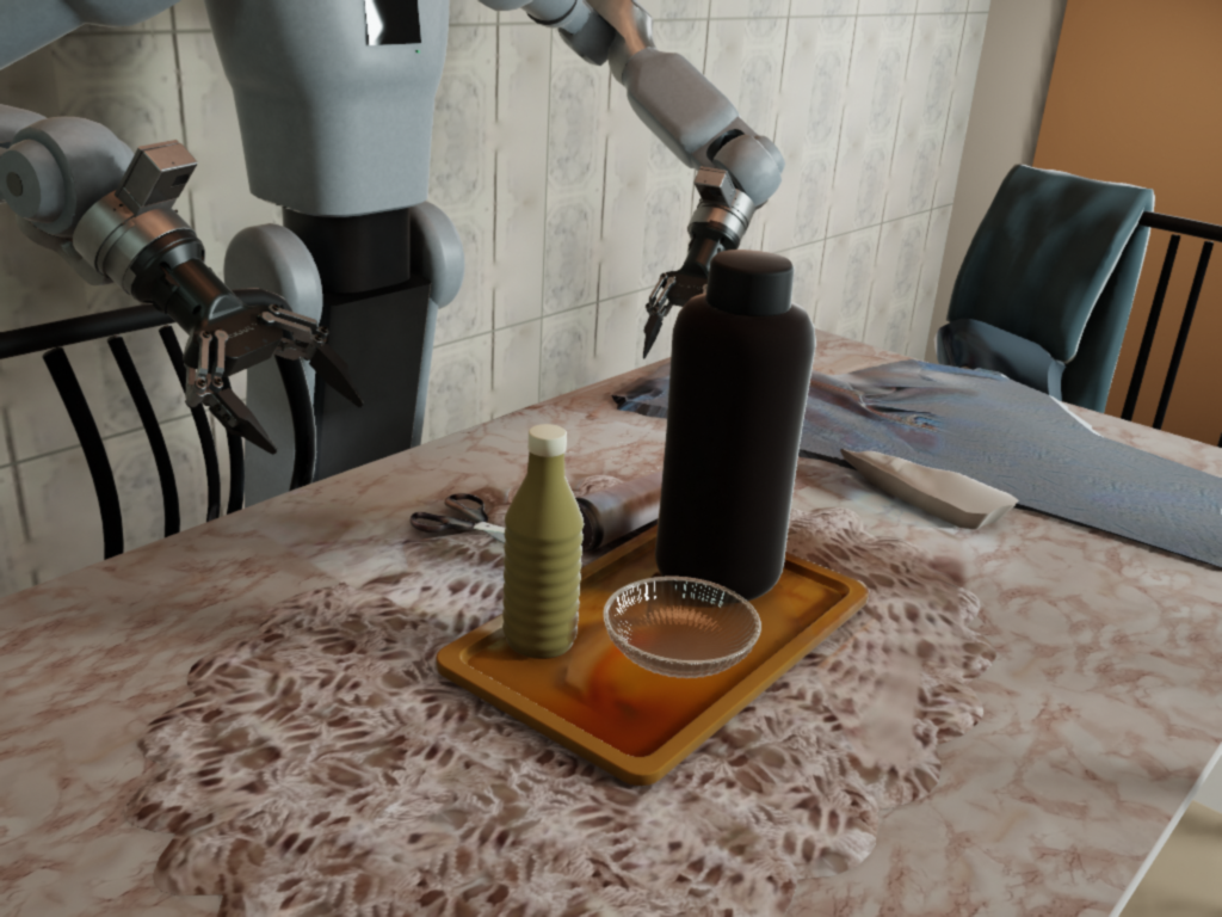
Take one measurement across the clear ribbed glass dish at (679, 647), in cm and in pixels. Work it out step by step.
Real size ≈ 12.2 cm
Edges: (606, 627), (761, 627)
Apparent size = 761 - 606 = 155 px
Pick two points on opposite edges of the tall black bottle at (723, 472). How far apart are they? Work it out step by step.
Real size ≈ 22.6 cm
Edges: (708, 581), (747, 316)
Apparent size = √((747 - 708)² + (581 - 316)²) = 268 px
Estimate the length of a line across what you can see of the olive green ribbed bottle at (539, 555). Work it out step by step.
Real size ≈ 5.7 cm
Edges: (505, 554), (581, 557)
Apparent size = √((581 - 505)² + (557 - 554)²) = 76 px
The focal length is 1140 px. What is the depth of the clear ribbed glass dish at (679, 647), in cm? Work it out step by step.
Distance from the camera = focal length × real size / apparent size = 1140 × 12.2 / 155 = 89.7 cm
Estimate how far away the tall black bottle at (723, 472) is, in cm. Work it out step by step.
Distance from the camera = focal length × real size / apparent size = 1140 × 22.6 / 268 = 96.1 cm
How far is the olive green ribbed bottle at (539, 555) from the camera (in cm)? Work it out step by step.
Distance from the camera = focal length × real size / apparent size = 1140 × 5.7 / 76 = 85.5 cm
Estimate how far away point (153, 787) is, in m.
0.741
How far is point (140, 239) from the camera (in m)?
0.888
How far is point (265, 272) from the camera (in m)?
1.273
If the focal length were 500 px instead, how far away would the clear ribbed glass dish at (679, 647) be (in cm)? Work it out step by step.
Distance from the camera = focal length × real size / apparent size = 500 × 12.2 / 155 = 39.4 cm
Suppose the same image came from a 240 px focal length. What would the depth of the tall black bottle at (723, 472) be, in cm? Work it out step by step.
Distance from the camera = focal length × real size / apparent size = 240 × 22.6 / 268 = 20.2 cm
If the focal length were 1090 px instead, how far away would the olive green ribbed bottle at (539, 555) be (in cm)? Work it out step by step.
Distance from the camera = focal length × real size / apparent size = 1090 × 5.7 / 76 = 81.8 cm
